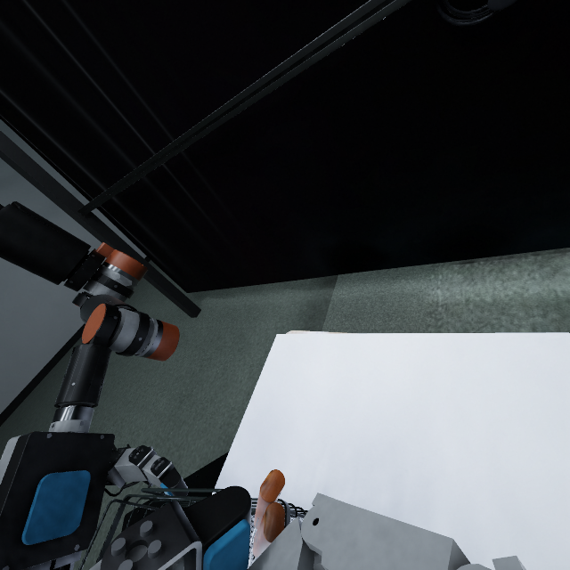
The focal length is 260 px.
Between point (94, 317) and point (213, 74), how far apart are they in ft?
2.88

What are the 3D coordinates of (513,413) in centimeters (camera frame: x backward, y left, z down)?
(-26.8, -23.5, 13.2)

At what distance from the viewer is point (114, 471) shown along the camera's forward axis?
0.34 meters

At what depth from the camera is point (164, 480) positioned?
1.002 ft

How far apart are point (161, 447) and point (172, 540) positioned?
1.67 metres

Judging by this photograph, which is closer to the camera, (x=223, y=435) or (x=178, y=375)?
(x=223, y=435)

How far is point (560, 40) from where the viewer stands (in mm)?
581

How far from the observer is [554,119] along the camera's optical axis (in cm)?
67.8

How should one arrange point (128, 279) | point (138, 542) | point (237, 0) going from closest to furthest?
point (138, 542), point (128, 279), point (237, 0)

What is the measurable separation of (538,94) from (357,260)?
77.1 centimetres

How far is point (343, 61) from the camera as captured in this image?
0.74 m

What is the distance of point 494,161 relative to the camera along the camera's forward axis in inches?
31.12

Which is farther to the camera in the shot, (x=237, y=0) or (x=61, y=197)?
(x=61, y=197)

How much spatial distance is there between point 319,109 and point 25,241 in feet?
2.76

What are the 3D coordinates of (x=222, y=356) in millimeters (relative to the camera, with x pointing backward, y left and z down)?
(-1667, 401, 458)

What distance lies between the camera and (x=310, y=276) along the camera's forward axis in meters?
1.49

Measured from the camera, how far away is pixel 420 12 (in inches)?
24.23

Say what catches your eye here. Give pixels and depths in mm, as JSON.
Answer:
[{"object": "black wire utensil holder", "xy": [117, 519], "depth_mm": 270}]
